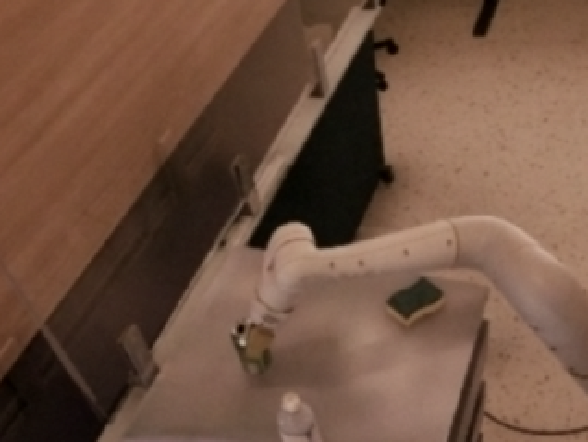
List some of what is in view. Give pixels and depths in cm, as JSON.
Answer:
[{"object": "plastic bottle", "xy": [304, 426], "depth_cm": 115.7}]

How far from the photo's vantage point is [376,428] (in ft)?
4.270

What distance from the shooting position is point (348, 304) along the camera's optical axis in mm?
1542

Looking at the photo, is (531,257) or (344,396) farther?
(344,396)

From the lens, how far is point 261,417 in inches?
53.33

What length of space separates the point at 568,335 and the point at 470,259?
197 millimetres

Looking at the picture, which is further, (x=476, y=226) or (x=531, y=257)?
(x=476, y=226)

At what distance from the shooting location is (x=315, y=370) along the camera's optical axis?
142.0cm

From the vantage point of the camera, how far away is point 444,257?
121.7 cm

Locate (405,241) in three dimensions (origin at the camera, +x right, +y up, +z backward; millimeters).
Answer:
(190, -37, -1206)

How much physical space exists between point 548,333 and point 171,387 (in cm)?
75.6

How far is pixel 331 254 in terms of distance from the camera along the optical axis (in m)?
1.168

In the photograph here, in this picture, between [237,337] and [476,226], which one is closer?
[476,226]

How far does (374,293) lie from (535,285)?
490mm

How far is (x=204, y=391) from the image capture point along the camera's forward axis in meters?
1.422

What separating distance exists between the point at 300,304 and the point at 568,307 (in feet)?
2.010

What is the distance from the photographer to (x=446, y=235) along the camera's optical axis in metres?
1.220

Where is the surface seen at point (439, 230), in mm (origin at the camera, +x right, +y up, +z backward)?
(249, -18, -1226)
